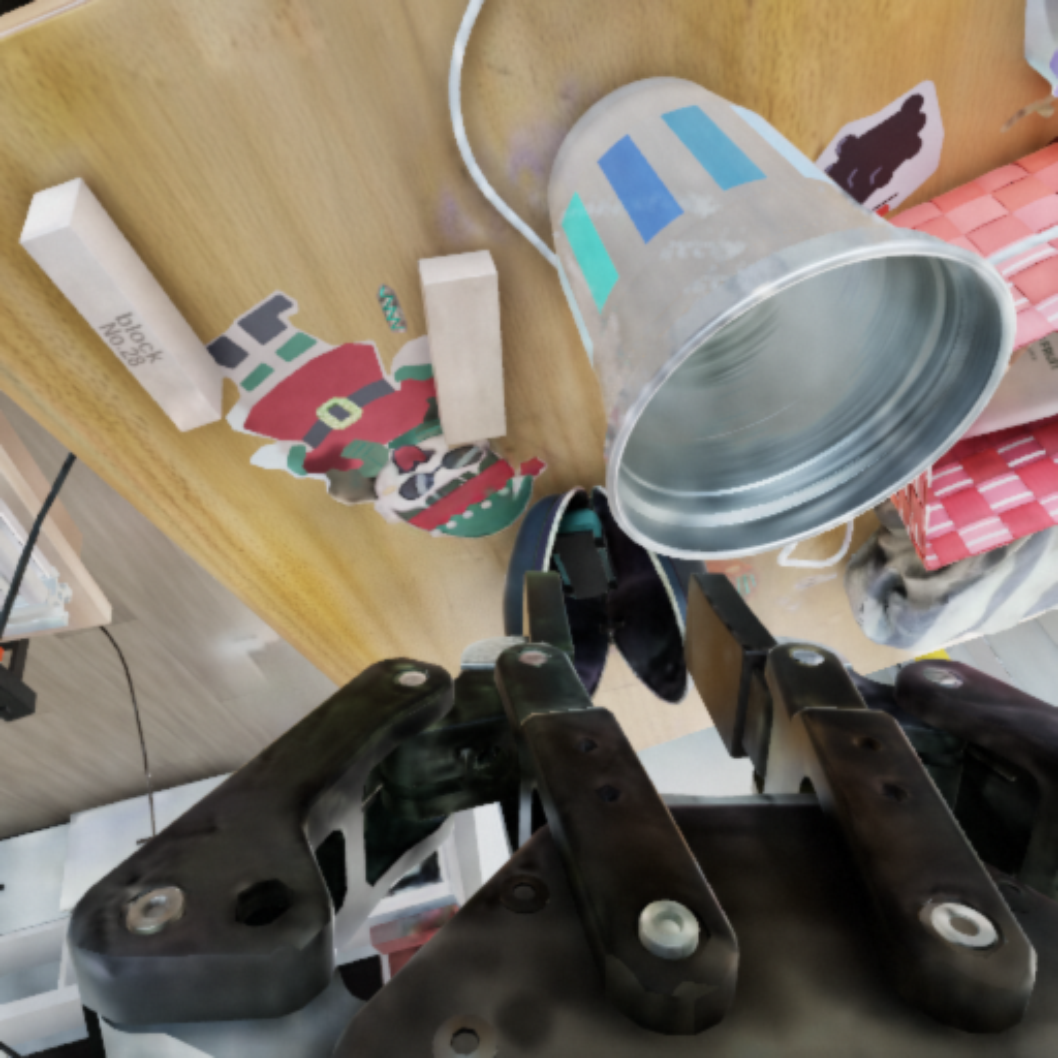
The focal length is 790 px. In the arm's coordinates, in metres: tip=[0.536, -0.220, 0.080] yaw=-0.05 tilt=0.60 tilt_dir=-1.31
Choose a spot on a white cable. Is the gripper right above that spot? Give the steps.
White cable: pixel (455, 108)
Going straight down, the gripper lands at: (481, 232)
Error right in the image ≈ -0.008 m
Error up in the image ≈ 0.041 m
Image right, in the arm's axes = (cos(yaw), sin(yaw)) = (cos(-0.05), sin(-0.05)) = (0.999, -0.050)
Image up, in the arm's axes = (-sin(yaw), cos(yaw)) = (0.050, 0.999)
Move = error right × image right + error up × image up = -0.008 × (0.999, -0.050) + 0.041 × (0.050, 0.999) = (-0.006, 0.041) m
Target = tip + move = (0.536, -0.220) + (-0.006, 0.041) = (0.530, -0.179) m
Length of the move = √((-0.006)² + 0.041²) = 0.041 m
Lined up (within 0.02 m)? 0.041 ≥ 0.02, so no
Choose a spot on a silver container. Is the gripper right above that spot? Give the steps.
Silver container: pixel (695, 290)
Going straight down, the gripper lands at: (481, 232)
Error right in the image ≈ 0.025 m
Error up in the image ≈ 0.046 m (measured parallel to the ground, though from here the point appears below the landing spot)
Image right, in the arm's axes = (cos(yaw), sin(yaw)) = (cos(-0.05), sin(-0.05)) = (0.999, -0.050)
Image up, in the arm's axes = (-sin(yaw), cos(yaw)) = (0.050, 0.999)
Move = error right × image right + error up × image up = 0.025 × (0.999, -0.050) + 0.046 × (0.050, 0.999) = (0.027, 0.045) m
Target = tip + move = (0.536, -0.220) + (0.027, 0.045) = (0.563, -0.175) m
Length of the move = √(0.027² + 0.045²) = 0.052 m
Lined up (within 0.02 m)? 0.052 ≥ 0.02, so no
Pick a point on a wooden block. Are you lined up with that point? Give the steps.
Wooden block: pixel (158, 335)
Going straight down, the gripper lands at: (481, 232)
Error right in the image ≈ -0.104 m
Error up in the image ≈ -0.009 m
Image right, in the arm's axes = (cos(yaw), sin(yaw)) = (cos(-0.05), sin(-0.05)) = (0.999, -0.050)
Image up, in the arm's axes = (-sin(yaw), cos(yaw)) = (0.050, 0.999)
Move = error right × image right + error up × image up = -0.104 × (0.999, -0.050) + (-0.009) × (0.050, 0.999) = (-0.104, -0.004) m
Target = tip + move = (0.536, -0.220) + (-0.104, -0.004) = (0.432, -0.224) m
Length of the move = √((-0.104)² + (-0.004)²) = 0.104 m
Lined up (within 0.02 m)? 0.104 ≥ 0.02, so no
